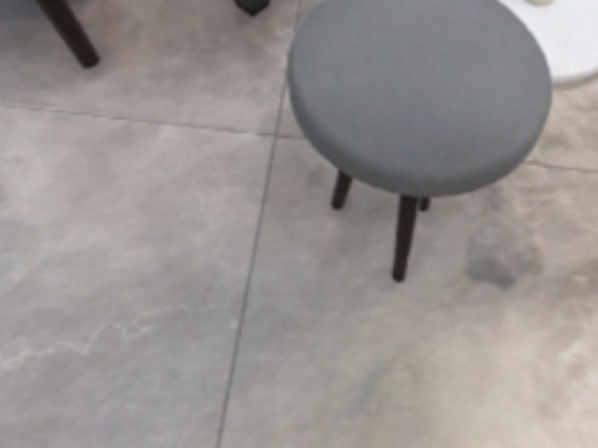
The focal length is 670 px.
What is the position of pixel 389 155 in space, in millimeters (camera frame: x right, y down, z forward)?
(92, -67, 643)

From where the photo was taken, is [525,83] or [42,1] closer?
[525,83]

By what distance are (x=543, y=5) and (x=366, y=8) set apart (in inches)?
19.70

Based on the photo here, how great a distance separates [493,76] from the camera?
679 millimetres

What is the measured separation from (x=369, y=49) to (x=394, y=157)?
0.432 feet

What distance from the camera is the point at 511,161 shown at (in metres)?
0.65

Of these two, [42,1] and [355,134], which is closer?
[355,134]

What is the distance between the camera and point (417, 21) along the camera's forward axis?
720mm

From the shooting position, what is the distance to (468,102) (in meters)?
0.66

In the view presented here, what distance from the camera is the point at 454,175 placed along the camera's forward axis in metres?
0.64

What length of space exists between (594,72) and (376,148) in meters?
0.60

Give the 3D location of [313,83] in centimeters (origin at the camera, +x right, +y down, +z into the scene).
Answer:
(2.2, -13.9, 68.8)

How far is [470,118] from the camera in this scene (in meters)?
0.65

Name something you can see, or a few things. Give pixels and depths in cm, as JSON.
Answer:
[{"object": "small grey round stool", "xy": [465, 81], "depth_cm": 67.8}]

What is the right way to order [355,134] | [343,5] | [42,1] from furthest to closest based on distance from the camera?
[42,1] → [343,5] → [355,134]

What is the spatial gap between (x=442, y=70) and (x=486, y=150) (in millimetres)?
103

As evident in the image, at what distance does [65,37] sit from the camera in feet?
3.46

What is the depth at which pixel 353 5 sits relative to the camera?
2.413 ft
